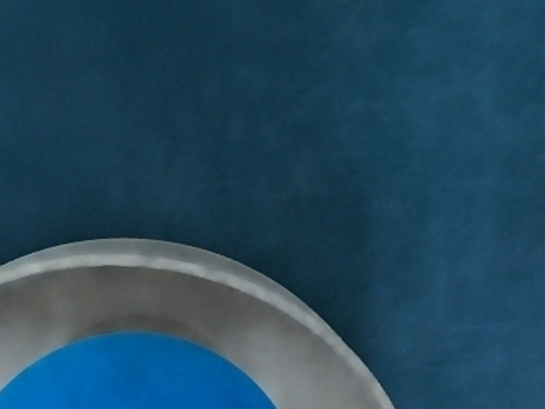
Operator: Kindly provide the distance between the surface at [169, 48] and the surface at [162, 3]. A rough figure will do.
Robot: It comes to 1 cm.
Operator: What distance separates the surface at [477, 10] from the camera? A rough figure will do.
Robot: 19 cm, roughly.
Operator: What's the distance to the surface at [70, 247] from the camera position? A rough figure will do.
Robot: About 15 cm from the camera.
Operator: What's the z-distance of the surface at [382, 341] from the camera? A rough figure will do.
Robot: The depth is 21 cm.
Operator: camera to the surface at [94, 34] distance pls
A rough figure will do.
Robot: Its depth is about 19 cm.
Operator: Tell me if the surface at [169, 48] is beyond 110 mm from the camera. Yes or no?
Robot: yes
